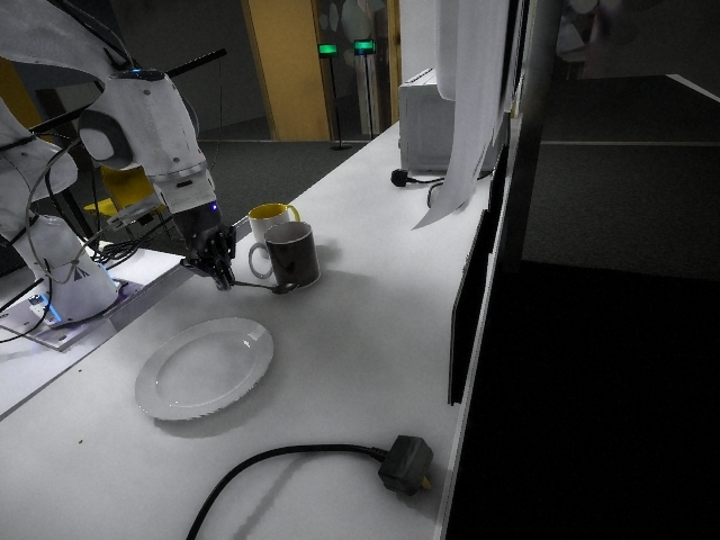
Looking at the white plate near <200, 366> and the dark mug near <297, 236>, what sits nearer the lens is the white plate.
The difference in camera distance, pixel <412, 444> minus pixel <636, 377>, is -1129 mm.
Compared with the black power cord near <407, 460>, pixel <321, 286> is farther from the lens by 333 mm.
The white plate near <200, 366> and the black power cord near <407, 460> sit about 335 mm from each other.
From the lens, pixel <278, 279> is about 680 mm away.
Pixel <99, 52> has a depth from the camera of 581 mm.
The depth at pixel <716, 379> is 1448 mm.
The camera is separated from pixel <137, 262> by 1159 mm.
